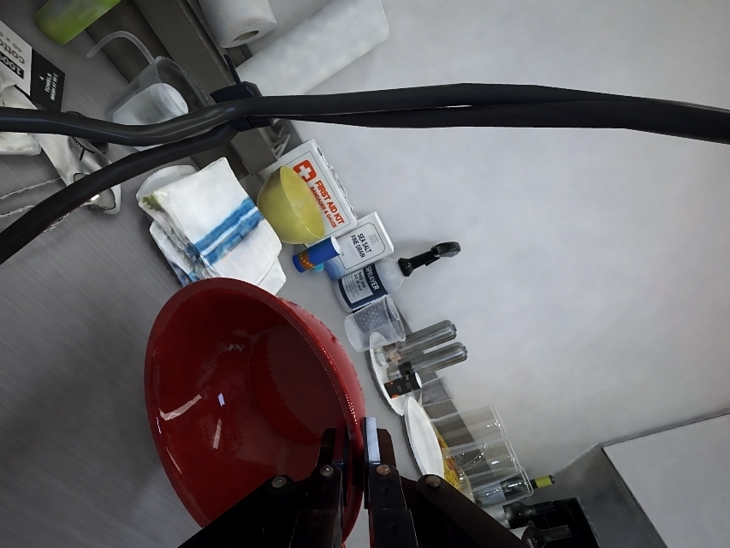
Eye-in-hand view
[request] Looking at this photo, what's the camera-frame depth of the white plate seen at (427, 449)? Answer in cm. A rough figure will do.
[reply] Relative to the camera, the white plate seen at (427, 449) sits at a depth of 97 centimetres.
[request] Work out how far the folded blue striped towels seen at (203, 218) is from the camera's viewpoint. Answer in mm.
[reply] The folded blue striped towels seen at (203, 218) appears at a camera distance of 381 millimetres.
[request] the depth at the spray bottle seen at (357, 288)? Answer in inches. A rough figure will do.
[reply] From the viewpoint of this photo, the spray bottle seen at (357, 288) is 31 inches away.
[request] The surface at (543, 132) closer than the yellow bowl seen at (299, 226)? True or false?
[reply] false
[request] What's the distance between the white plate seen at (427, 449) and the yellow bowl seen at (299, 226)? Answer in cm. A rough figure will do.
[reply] The distance of the white plate seen at (427, 449) from the yellow bowl seen at (299, 226) is about 76 centimetres.
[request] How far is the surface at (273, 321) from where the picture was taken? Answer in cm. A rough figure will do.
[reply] The camera sees the surface at (273, 321) at a depth of 24 centimetres.
